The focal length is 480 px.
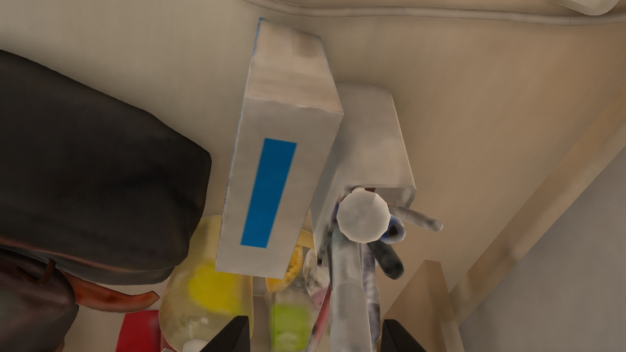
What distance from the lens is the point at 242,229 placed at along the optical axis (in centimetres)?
30.3

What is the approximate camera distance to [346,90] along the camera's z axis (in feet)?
1.104

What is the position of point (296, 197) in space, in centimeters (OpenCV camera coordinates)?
(-1.0, 1.3, 28.7)

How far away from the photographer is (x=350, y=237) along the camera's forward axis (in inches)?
5.94

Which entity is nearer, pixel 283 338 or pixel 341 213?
pixel 341 213

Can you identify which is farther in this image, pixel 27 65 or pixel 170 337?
pixel 170 337

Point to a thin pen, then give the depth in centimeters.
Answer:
[429,226], 24.6 centimeters

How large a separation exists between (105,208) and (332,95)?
0.522ft

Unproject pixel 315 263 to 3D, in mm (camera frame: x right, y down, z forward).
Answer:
(3, 82, 445)

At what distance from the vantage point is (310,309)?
476 millimetres

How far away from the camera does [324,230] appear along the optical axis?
0.977 feet

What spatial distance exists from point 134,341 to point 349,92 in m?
0.358

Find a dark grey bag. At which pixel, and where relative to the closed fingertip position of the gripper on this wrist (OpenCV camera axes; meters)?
(89,185), offset (-0.136, -0.033, 0.176)

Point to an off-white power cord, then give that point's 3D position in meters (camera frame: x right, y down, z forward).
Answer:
(552,19), at (0.154, -0.101, 0.307)

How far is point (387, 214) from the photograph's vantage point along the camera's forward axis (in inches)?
5.92

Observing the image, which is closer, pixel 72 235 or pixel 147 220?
pixel 72 235

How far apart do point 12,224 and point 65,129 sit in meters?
0.062

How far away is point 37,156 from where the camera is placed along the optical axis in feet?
0.909

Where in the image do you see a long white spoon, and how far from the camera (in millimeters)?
[374,217], 146 millimeters

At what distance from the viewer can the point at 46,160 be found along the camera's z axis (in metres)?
0.278

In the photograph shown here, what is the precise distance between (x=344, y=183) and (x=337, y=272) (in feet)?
0.180
